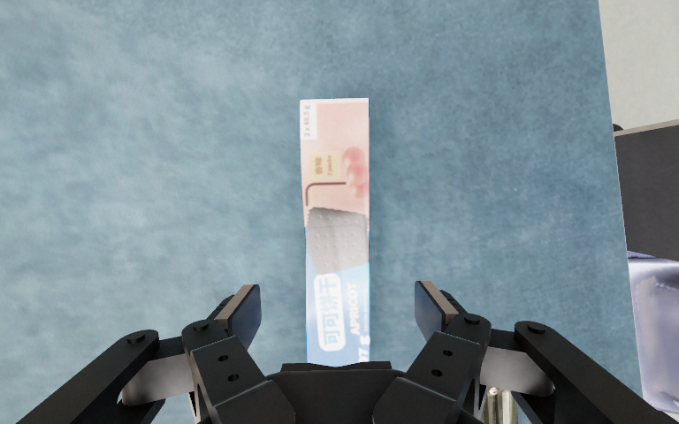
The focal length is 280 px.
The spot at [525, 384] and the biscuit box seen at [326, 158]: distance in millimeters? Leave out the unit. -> 163
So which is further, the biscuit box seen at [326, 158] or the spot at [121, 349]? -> biscuit box seen at [326, 158]
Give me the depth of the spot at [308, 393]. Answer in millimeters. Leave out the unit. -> 69
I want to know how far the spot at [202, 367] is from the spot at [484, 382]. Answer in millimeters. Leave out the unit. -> 88
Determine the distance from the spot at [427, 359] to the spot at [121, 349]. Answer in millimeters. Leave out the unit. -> 91
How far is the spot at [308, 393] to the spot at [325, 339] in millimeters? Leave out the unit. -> 158
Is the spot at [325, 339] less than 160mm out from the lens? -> No.
